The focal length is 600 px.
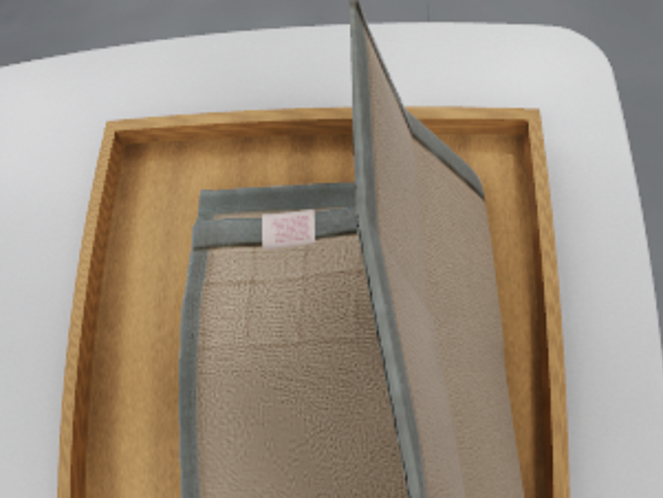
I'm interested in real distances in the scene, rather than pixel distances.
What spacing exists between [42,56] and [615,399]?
1.655m

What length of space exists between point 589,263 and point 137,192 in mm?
267

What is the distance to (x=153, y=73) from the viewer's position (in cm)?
39.0

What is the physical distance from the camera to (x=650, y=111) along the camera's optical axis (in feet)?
3.984

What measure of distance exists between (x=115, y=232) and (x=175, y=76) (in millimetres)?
117

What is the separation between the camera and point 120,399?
1.006 ft

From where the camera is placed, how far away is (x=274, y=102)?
0.369m

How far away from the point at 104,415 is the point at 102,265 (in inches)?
3.37

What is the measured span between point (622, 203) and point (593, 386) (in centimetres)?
11.1

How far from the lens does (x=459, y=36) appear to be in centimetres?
37.4

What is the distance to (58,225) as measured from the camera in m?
0.357

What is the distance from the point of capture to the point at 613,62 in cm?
127.1

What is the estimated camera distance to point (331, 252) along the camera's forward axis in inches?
12.44

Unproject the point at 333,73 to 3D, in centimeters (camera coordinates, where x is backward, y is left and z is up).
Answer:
(-37.2, 0.0, 11.2)

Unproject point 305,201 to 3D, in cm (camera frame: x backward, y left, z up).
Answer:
(-33.0, 1.5, 2.6)

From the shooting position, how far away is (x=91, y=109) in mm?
386

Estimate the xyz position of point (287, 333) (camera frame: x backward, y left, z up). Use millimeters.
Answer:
(-302, 23, -43)
